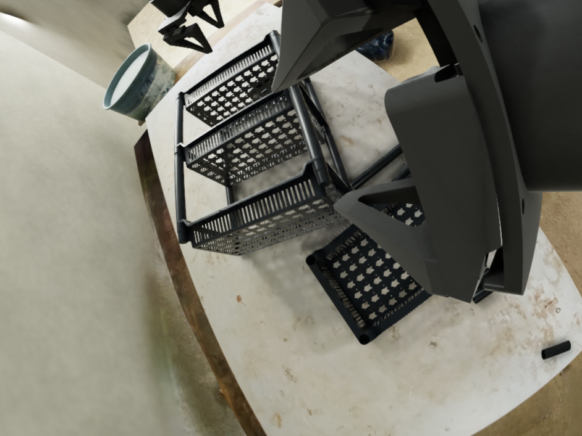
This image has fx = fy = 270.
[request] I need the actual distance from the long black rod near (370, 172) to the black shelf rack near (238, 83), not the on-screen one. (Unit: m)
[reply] ~0.30 m
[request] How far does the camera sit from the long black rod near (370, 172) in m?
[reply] ~0.44 m
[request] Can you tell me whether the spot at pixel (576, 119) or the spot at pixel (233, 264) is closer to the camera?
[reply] the spot at pixel (576, 119)
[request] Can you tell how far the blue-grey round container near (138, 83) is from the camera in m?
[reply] ~0.95 m
